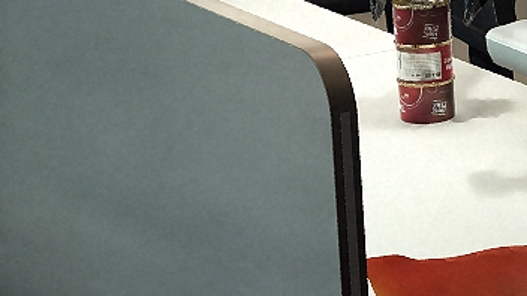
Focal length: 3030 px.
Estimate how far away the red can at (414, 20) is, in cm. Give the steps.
Physical span ≈ 5.3 cm
Opposite edges: (394, 22), (451, 17)
Apparent span = sqrt((451 - 394)^2 + (22 - 17)^2) = 57 px
Distance = focal length * physical span / apparent span = 3030 * 5.3 / 57 = 281.7 cm
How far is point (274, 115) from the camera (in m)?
1.66
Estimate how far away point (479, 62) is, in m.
4.40
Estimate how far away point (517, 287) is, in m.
2.00
